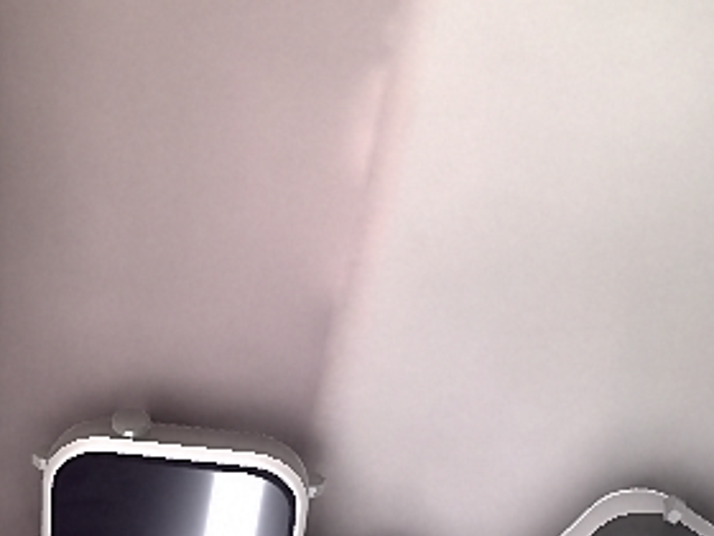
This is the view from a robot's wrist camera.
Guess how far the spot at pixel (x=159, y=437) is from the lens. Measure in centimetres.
23.5 cm
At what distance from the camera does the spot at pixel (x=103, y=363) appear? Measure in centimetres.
23.9 cm
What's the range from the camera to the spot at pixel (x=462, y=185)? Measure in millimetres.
223 mm
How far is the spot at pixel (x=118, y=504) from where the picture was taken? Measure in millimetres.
237 mm
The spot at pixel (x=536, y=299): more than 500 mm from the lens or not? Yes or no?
no
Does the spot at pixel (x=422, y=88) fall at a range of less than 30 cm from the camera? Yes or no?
yes
